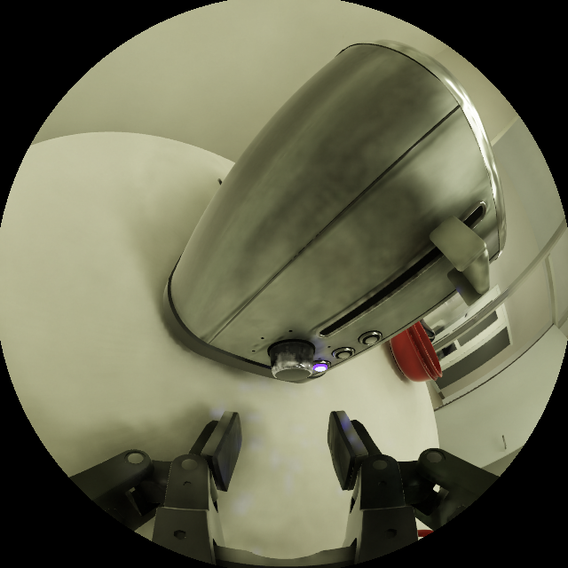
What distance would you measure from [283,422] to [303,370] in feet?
0.22

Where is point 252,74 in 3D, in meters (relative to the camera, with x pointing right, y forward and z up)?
(-0.083, 0.311, 0.548)

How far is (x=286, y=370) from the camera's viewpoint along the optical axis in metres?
0.09

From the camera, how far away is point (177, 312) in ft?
0.33

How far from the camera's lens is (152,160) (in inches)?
8.00

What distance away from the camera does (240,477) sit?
0.249 feet

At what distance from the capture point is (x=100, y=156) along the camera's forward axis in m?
0.13

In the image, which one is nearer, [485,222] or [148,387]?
[485,222]

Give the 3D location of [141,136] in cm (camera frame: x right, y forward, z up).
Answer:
(-25.4, 22.0, 26.3)

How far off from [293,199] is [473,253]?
0.06 metres

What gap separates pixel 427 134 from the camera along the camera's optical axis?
3.4cm

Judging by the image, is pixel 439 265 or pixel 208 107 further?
pixel 208 107

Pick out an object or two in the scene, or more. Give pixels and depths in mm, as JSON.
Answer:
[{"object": "red bowl", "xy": [422, 336], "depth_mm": 387}, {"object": "silver toaster", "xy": [278, 251], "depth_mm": 64}]

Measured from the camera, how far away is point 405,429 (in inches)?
8.30

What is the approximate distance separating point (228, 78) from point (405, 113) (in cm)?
54.4

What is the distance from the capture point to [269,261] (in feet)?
0.22

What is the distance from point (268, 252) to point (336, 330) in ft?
0.17

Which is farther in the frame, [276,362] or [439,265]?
[276,362]
